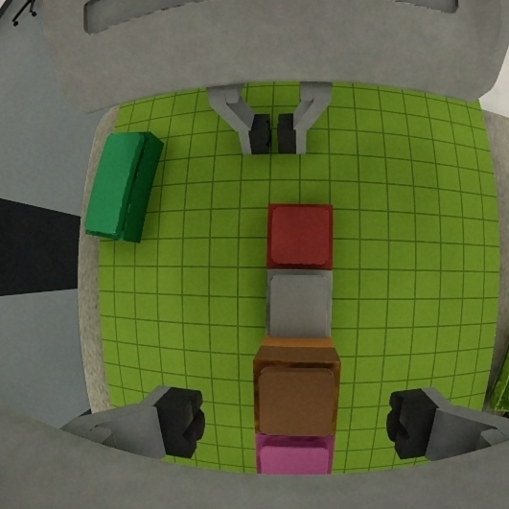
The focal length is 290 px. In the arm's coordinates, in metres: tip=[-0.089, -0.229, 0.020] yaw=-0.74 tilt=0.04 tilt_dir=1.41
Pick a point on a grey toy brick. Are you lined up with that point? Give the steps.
Grey toy brick: at (304, 308)
Spot straight below the gripper: (296, 403)
Gap right in the picture ≈ 0.003 m
Gap up in the picture ≈ 0.028 m
Picture right, in the arm's axes = (cos(yaw), sin(yaw)) = (cos(-0.74), sin(-0.74)) = (0.738, -0.674)
Picture up, in the arm's axes = (-sin(yaw), cos(yaw)) = (0.674, 0.738)
Move = gap right · picture right + gap up · picture up = 0.003 · (0.738, -0.674) + 0.028 · (0.674, 0.738) = (0.021, 0.019) m
Goal = tip + move = (-0.089, -0.229) + (0.021, 0.019) = (-0.068, -0.210) m
Distance to move = √(0.021² + 0.019²) = 0.028 m
Lined up (within 0.02 m)? 0.028 ≥ 0.02, so no
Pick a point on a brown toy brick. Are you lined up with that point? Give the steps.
Brown toy brick: at (294, 379)
Spot straight below the gripper: (296, 403)
Gap right in the picture ≈ -0.001 m
Gap up in the picture ≈ 0.009 m
Picture right, in the arm's axes = (cos(yaw), sin(yaw)) = (cos(-0.74), sin(-0.74)) = (0.738, -0.674)
Picture up, in the arm's axes = (-sin(yaw), cos(yaw)) = (0.674, 0.738)
Move = gap right · picture right + gap up · picture up = -0.001 · (0.738, -0.674) + 0.009 · (0.674, 0.738) = (0.005, 0.007) m
Goal = tip + move = (-0.089, -0.229) + (0.005, 0.007) = (-0.084, -0.222) m
Distance to move = √(0.005² + 0.007²) = 0.009 m
Lined up (within 0.02 m)? 0.009 < 0.02, so yes
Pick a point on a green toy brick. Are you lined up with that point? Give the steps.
Green toy brick: at (133, 172)
Spot straight below the gripper: (296, 403)
Gap right in the picture ≈ -0.090 m
Gap up in the picture ≈ 0.099 m
Picture right, in the arm's axes = (cos(yaw), sin(yaw)) = (cos(-0.74), sin(-0.74)) = (0.738, -0.674)
Picture up, in the arm's axes = (-sin(yaw), cos(yaw)) = (0.674, 0.738)
Move = gap right · picture right + gap up · picture up = -0.090 · (0.738, -0.674) + 0.099 · (0.674, 0.738) = (0.000, 0.134) m
Goal = tip + move = (-0.089, -0.229) + (0.000, 0.134) = (-0.089, -0.095) m
Distance to move = √(0.000² + 0.134²) = 0.134 m
Lined up (within 0.02 m)? 0.134 ≥ 0.02, so no
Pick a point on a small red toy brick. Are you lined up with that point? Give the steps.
Small red toy brick: at (290, 224)
Spot straight below the gripper: (296, 403)
Gap right in the picture ≈ -0.004 m
Gap up in the picture ≈ 0.067 m
Picture right, in the arm's axes = (cos(yaw), sin(yaw)) = (cos(-0.74), sin(-0.74)) = (0.738, -0.674)
Picture up, in the arm's axes = (-sin(yaw), cos(yaw)) = (0.674, 0.738)
Move = gap right · picture right + gap up · picture up = -0.004 · (0.738, -0.674) + 0.067 · (0.674, 0.738) = (0.042, 0.052) m
Goal = tip + move = (-0.089, -0.229) + (0.042, 0.052) = (-0.047, -0.177) m
Distance to move = √(0.042² + 0.052²) = 0.067 m
Lined up (within 0.02 m)? 0.067 ≥ 0.02, so no
